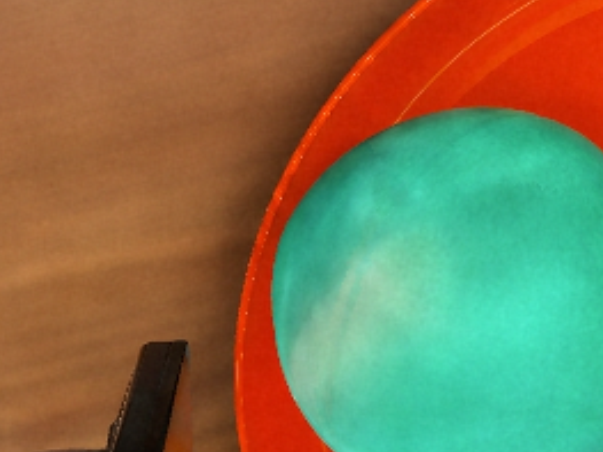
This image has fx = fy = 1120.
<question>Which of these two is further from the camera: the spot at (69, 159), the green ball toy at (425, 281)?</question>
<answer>The spot at (69, 159).</answer>
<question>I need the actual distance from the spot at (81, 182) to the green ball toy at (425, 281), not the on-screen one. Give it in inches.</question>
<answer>3.3 inches.</answer>
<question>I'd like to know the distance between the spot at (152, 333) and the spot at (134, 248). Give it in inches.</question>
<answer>0.7 inches.</answer>
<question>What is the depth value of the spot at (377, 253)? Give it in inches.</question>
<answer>6.4 inches.</answer>
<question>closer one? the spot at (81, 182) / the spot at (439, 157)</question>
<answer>The spot at (439, 157).</answer>
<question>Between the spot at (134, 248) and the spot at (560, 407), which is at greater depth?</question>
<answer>The spot at (134, 248).</answer>
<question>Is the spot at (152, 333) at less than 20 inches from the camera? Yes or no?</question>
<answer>Yes.</answer>
